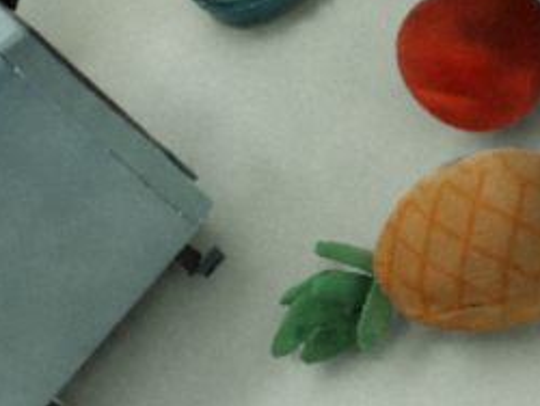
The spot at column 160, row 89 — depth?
111.2 cm.
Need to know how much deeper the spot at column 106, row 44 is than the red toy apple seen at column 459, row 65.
28.6 cm.
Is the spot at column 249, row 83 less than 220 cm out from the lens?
Yep.
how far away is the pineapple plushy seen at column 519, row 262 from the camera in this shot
81.0 cm.
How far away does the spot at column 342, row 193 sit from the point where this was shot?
97.4 cm.
